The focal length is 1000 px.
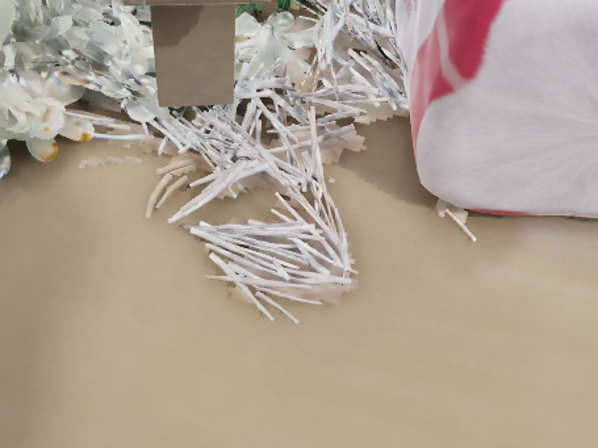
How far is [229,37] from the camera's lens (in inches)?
10.39

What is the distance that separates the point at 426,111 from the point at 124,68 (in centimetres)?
9.3

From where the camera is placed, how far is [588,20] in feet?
0.76

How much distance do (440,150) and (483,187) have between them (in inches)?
0.73

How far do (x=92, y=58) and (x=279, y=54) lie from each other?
0.06 metres

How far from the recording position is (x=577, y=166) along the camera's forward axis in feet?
0.88

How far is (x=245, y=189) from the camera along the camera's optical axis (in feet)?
0.95

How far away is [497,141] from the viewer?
26.0cm

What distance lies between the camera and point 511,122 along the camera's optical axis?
256mm

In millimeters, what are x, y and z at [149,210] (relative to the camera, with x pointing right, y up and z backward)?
(-41, 3, -284)

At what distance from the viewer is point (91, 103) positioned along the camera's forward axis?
0.31m

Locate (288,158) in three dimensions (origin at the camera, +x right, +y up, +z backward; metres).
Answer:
(-0.003, 0.019, -0.298)

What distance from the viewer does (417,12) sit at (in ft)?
0.94

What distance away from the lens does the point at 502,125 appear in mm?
256

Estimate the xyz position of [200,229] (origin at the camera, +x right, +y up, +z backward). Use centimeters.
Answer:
(-2.7, -0.2, -28.0)
